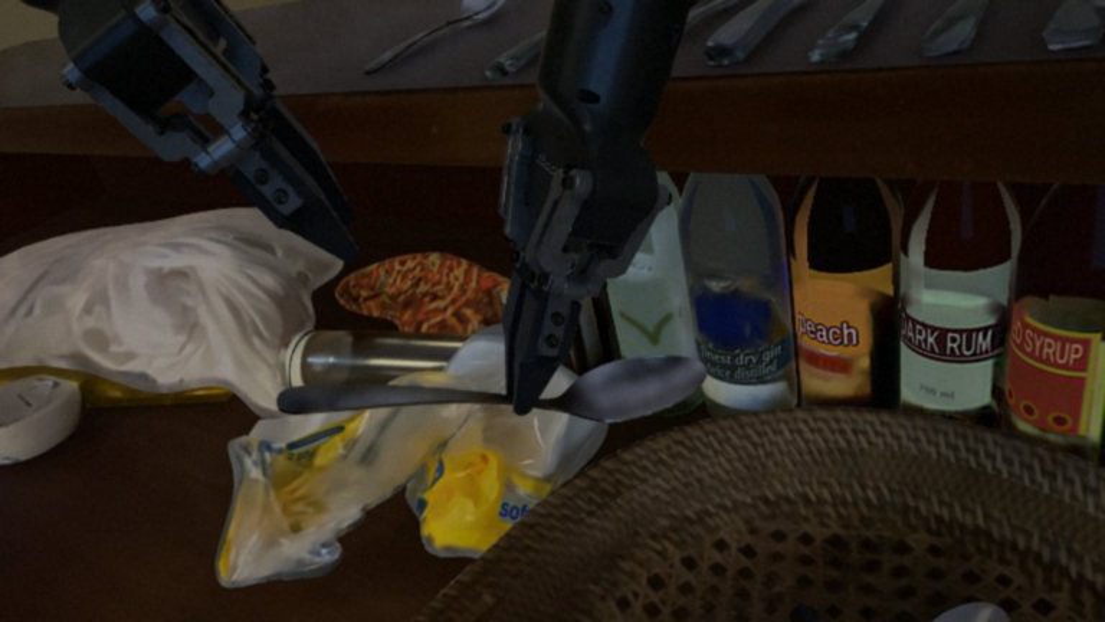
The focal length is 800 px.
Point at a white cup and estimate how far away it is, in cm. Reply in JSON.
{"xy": [53, 400], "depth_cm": 84.6}
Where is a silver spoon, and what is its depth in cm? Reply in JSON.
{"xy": [633, 389], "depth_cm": 38.2}
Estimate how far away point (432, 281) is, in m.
0.821
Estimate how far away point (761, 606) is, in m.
0.512
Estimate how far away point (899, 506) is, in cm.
54.0
